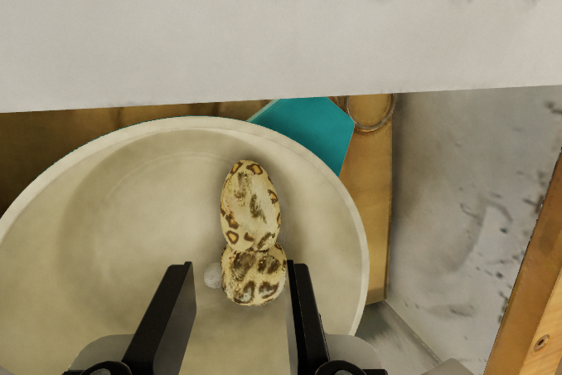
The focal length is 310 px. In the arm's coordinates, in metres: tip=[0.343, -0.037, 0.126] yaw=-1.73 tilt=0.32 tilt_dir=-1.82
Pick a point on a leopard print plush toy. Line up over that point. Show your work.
Leopard print plush toy: pixel (262, 260)
Going straight down, the gripper lands at: (213, 214)
Error right in the picture ≈ 0.016 m
Error up in the picture ≈ -0.011 m
Picture right, in the arm's axes = (cos(yaw), sin(yaw)) = (cos(-1.73), sin(-1.73)) = (-0.159, -0.987)
Picture up, in the arm's axes = (-sin(yaw), cos(yaw)) = (0.987, -0.159)
Move = error right * picture right + error up * picture up = 0.016 * (-0.159, -0.987) + (-0.011) * (0.987, -0.159) = (-0.013, -0.014) m
Goal = tip + move = (0.343, -0.037) + (-0.013, -0.014) = (0.330, -0.051) m
Length of the move = sqrt((-0.013)^2 + (-0.014)^2) = 0.019 m
Already lined up (within 0.02 m)? 0.019 < 0.02, so yes
